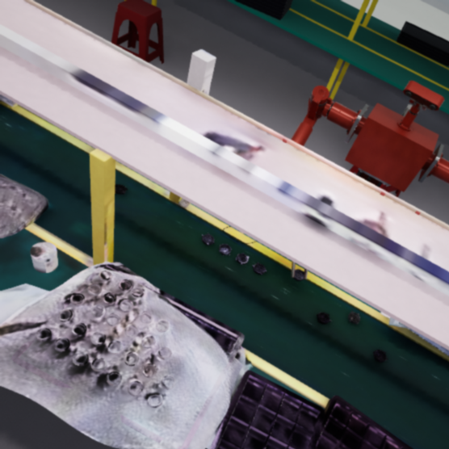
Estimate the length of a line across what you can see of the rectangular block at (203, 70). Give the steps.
True size ≈ 7.7 cm
Opposite edges: (189, 68), (213, 73)
Apparent size = √((213 - 189)² + (73 - 68)²) = 25 px
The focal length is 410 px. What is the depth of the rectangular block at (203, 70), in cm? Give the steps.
Distance = focal length × true size / apparent size = 410 × 7.7 / 25 = 126.3 cm
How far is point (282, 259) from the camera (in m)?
1.691
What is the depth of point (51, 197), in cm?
157.1
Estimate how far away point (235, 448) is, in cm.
114.8
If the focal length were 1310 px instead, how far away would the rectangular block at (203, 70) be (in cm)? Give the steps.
Distance = focal length × true size / apparent size = 1310 × 7.7 / 25 = 403.5 cm
